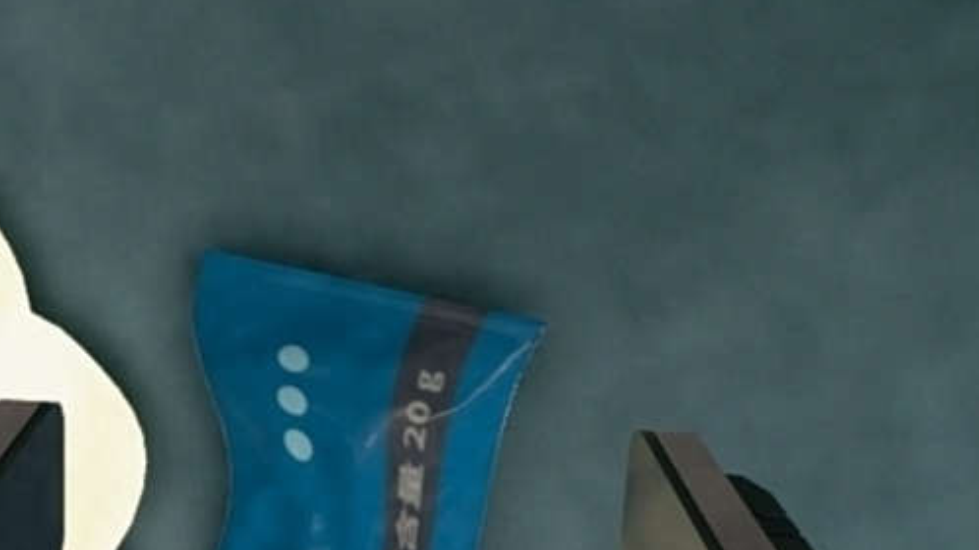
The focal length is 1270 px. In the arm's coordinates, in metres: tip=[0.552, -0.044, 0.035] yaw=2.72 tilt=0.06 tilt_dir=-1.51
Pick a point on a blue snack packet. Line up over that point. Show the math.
Blue snack packet: at (396, 482)
Spot straight below the gripper: (364, 342)
Error right in the picture ≈ 0.007 m
Error up in the picture ≈ -0.024 m
Picture right, in the arm's axes = (cos(yaw), sin(yaw)) = (cos(2.72), sin(2.72)) = (-0.912, 0.409)
Picture up, in the arm's axes = (-sin(yaw), cos(yaw)) = (-0.409, -0.912)
Move = error right × picture right + error up × picture up = 0.007 × (-0.912, 0.409) + (-0.024) × (-0.409, -0.912) = (0.003, 0.025) m
New position = tip + move = (0.552, -0.044) + (0.003, 0.025) = (0.555, -0.019) m
Distance to move = √(0.003² + 0.025²) = 0.025 m
Lined up before the move (within 0.02 m)? 0.025 ≥ 0.02, so no
